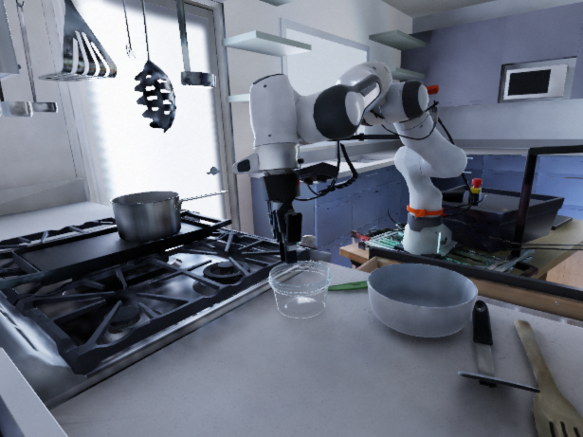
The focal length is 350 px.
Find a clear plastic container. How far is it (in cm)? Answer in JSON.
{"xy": [300, 289], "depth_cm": 59.4}
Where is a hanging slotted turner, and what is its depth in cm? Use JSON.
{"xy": [73, 14], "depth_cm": 40.7}
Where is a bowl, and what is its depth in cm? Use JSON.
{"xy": [421, 290], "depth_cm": 67.7}
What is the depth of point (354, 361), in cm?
50.9
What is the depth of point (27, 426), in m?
0.290
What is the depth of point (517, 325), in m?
0.568
